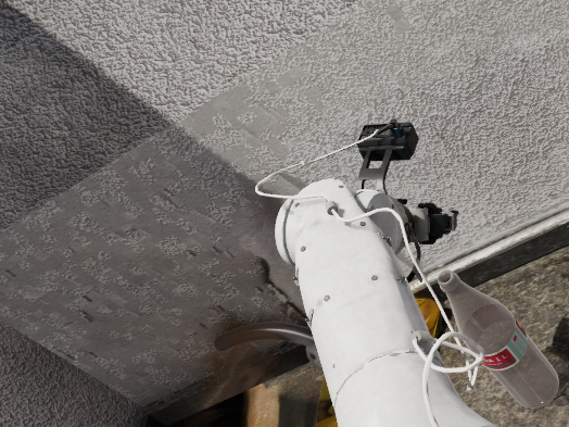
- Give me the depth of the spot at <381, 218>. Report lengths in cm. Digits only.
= 54.9
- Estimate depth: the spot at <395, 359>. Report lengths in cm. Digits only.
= 39.7
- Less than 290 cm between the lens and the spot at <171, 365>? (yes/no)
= Yes.
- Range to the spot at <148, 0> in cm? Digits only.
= 85.7
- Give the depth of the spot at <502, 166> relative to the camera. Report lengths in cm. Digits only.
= 101.0
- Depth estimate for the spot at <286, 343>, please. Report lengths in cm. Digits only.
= 135.1
